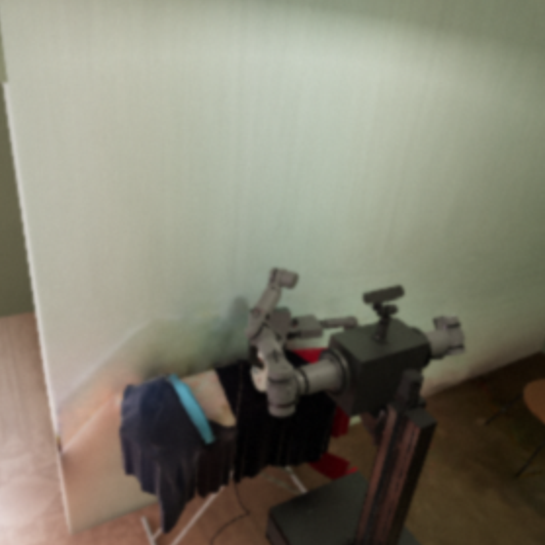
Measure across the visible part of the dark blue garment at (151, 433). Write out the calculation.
Actual span ≈ 54.3 cm
Endpoints: (127, 385), (187, 501)
Span in the image = √((187 − 127)² + (501 − 385)²) = 131 px
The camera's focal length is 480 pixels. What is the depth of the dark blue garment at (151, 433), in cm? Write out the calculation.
Depth = focal length × actual span / span in the image = 480 × 54.3 / 131 = 199.0 cm
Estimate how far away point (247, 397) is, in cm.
211.3
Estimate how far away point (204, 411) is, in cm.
202.0
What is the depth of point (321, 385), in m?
1.60
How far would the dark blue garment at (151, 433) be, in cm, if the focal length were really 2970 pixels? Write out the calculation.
Depth = focal length × actual span / span in the image = 2970 × 54.3 / 131 = 1231.1 cm
